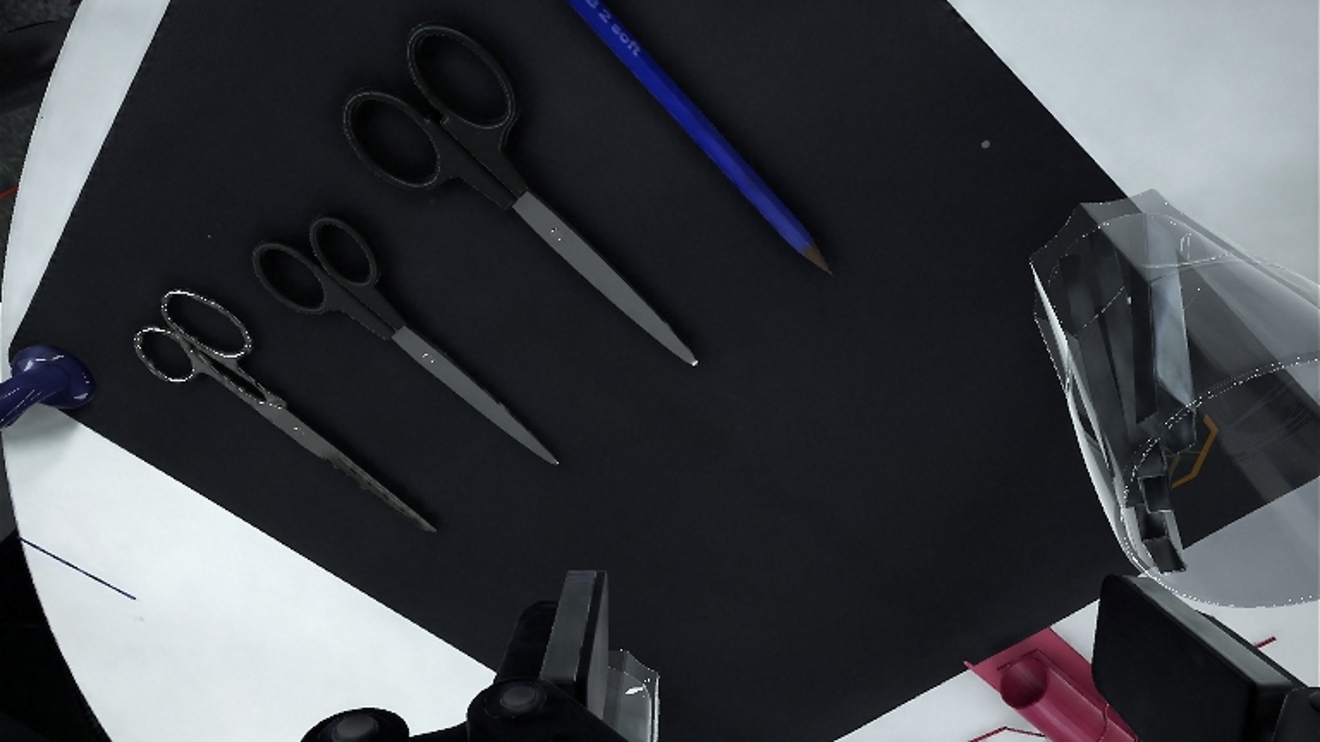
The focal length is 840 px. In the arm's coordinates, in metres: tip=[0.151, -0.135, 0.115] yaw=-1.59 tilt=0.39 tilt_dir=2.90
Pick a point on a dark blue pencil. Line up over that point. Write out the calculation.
Dark blue pencil: at (781, 218)
Spot straight below the gripper: (802, 243)
Gap right in the picture ~ -0.008 m
Gap up in the picture ~ 0.009 m
Picture right, in the arm's axes = (cos(yaw), sin(yaw)) = (cos(-1.59), sin(-1.59)) = (-0.019, -1.000)
Picture up, in the arm's axes = (-sin(yaw), cos(yaw)) = (1.000, -0.019)
Move = gap right * picture right + gap up * picture up = -0.008 * (-0.019, -1.000) + 0.009 * (1.000, -0.019) = (0.009, 0.008) m
Target = tip + move = (0.151, -0.135) + (0.009, 0.008) = (0.160, -0.127) m
Distance to move = sqrt(0.009**2 + 0.008**2) = 0.012 m
Lined up before moving (within 0.02 m)? 0.012 < 0.02, so yes
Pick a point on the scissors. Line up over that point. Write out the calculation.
Scissors: at (459, 139)
Spot straight below the gripper: (802, 243)
Gap right in the picture ~ -0.119 m
Gap up in the picture ~ 0.034 m
Picture right, in the arm's axes = (cos(yaw), sin(yaw)) = (cos(-1.59), sin(-1.59)) = (-0.019, -1.000)
Picture up, in the arm's axes = (-sin(yaw), cos(yaw)) = (1.000, -0.019)
Move = gap right * picture right + gap up * picture up = -0.119 * (-0.019, -1.000) + 0.034 * (1.000, -0.019) = (0.036, 0.118) m
Target = tip + move = (0.151, -0.135) + (0.036, 0.118) = (0.187, -0.017) m
Distance to move = sqrt(0.036**2 + 0.118**2) = 0.123 m
Lined up before moving (within 0.02 m)? 0.123 >= 0.02, so no
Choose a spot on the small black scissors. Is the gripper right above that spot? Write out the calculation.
Small black scissors: at (396, 327)
Spot straight below the gripper: (802, 243)
Gap right in the picture ~ -0.155 m
Gap up in the picture ~ -0.043 m
Picture right, in the arm's axes = (cos(yaw), sin(yaw)) = (cos(-1.59), sin(-1.59)) = (-0.019, -1.000)
Picture up, in the arm's axes = (-sin(yaw), cos(yaw)) = (1.000, -0.019)
Move = gap right * picture right + gap up * picture up = -0.155 * (-0.019, -1.000) + (-0.043) * (1.000, -0.019) = (-0.040, 0.156) m
Target = tip + move = (0.151, -0.135) + (-0.040, 0.156) = (0.111, 0.021) m
Distance to move = sqrt((-0.040)**2 + 0.156**2) = 0.161 m
Lined up (within 0.02 m)? 0.161 >= 0.02, so no
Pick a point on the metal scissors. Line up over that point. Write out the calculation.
Metal scissors: at (327, 445)
Spot straight below the gripper: (802, 243)
Gap right in the picture ~ -0.198 m
Gap up in the picture ~ -0.106 m
Picture right, in the arm's axes = (cos(yaw), sin(yaw)) = (cos(-1.59), sin(-1.59)) = (-0.019, -1.000)
Picture up, in the arm's axes = (-sin(yaw), cos(yaw)) = (1.000, -0.019)
Move = gap right * picture right + gap up * picture up = -0.198 * (-0.019, -1.000) + (-0.106) * (1.000, -0.019) = (-0.102, 0.200) m
Target = tip + move = (0.151, -0.135) + (-0.102, 0.200) = (0.049, 0.065) m
Distance to move = sqrt((-0.102)**2 + 0.200**2) = 0.225 m
Lined up before moving (within 0.02 m)? 0.225 >= 0.02, so no
